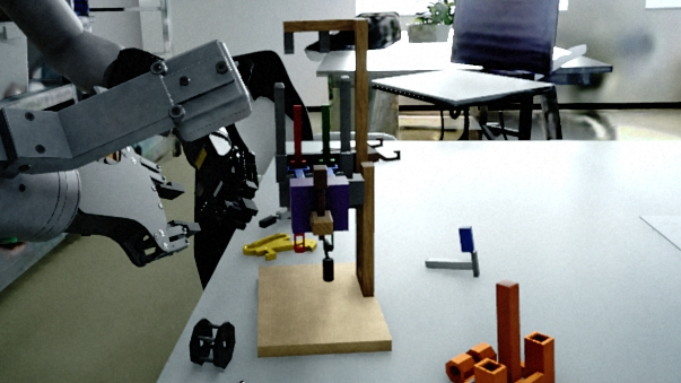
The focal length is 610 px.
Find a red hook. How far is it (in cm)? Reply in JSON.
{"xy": [297, 120], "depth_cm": 61.6}
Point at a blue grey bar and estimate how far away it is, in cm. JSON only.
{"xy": [466, 264], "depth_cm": 70.3}
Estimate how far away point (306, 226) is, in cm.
55.3
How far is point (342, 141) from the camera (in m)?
0.601
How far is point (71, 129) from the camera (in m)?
0.324
